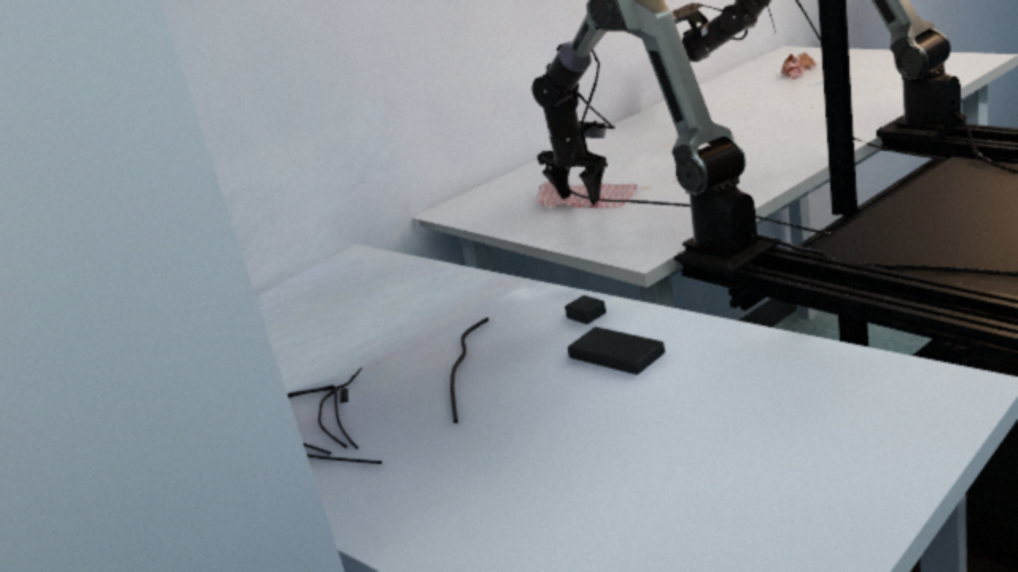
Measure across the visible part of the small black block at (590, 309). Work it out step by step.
Real size ≈ 5.9 cm
Edges: (565, 309), (606, 309)
Apparent size = 606 − 565 = 41 px
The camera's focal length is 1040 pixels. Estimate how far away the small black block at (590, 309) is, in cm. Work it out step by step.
Distance = focal length × real size / apparent size = 1040 × 5.9 / 41 = 149.7 cm
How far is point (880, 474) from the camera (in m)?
1.057
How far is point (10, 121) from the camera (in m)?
0.770
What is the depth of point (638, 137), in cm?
222.4
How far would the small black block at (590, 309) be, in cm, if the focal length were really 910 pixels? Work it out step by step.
Distance = focal length × real size / apparent size = 910 × 5.9 / 41 = 131.0 cm
